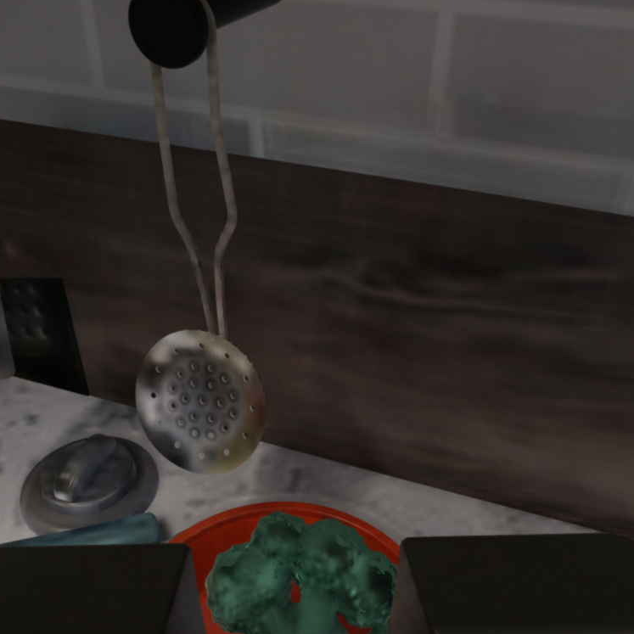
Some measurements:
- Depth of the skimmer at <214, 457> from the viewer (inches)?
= 8.1
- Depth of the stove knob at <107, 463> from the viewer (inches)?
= 10.6
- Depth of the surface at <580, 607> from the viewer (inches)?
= 1.7
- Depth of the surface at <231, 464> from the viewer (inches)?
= 8.0
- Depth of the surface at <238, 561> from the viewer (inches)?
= 6.4
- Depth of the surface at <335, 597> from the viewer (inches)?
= 6.3
